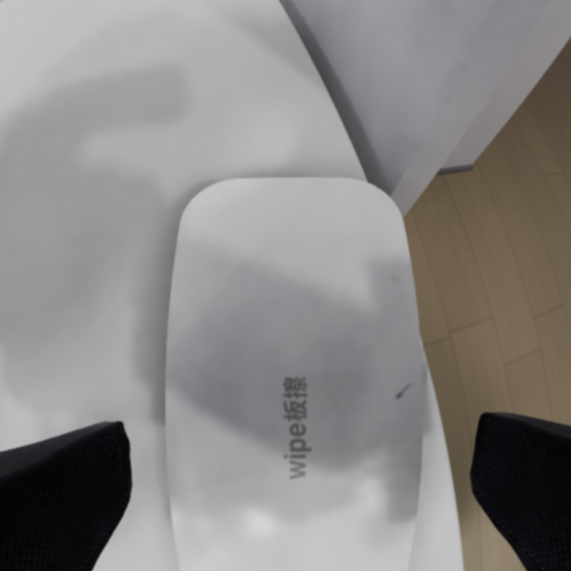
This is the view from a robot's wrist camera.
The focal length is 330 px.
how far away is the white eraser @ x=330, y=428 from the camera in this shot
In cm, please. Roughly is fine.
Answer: Approx. 7 centimetres
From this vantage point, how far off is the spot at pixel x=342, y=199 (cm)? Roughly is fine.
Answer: Approx. 9 centimetres
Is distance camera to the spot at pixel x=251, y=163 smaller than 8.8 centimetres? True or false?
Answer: False
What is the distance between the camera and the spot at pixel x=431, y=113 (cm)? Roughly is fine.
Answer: Approx. 9 centimetres
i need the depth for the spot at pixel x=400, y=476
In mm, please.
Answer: Approx. 65 millimetres
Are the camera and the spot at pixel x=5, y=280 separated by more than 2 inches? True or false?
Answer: True
